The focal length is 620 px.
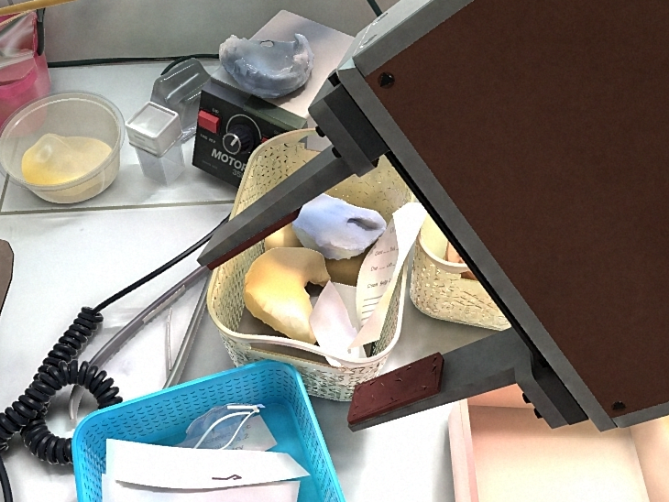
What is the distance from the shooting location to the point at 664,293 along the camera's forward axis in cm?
18.6

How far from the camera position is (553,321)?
0.198 metres

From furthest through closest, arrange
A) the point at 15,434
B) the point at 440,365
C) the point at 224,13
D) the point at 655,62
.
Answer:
the point at 224,13, the point at 15,434, the point at 440,365, the point at 655,62

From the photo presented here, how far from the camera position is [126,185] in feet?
1.701

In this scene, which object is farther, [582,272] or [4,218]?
[4,218]

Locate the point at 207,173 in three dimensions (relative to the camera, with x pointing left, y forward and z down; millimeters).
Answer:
(110, 531, -67)

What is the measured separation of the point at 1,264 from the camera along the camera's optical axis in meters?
0.463

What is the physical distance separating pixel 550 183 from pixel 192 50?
0.509 metres

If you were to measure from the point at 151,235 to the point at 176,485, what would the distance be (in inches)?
8.56

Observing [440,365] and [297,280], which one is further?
[297,280]

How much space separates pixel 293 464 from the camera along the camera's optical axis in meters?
0.376

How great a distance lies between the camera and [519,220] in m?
0.181

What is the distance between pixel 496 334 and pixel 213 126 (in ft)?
1.027

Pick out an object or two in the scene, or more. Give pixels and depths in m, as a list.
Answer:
- folded work order (198, 495): 0.341 m
- work slip (379, 277): 0.424 m
- yellow dental cast (284, 313): 0.384 m

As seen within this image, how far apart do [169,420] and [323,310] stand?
11.9 centimetres

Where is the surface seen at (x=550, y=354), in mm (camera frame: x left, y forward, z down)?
(-68, 205, 33)

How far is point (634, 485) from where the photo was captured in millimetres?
403

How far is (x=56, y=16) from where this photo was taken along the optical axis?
21.93 inches
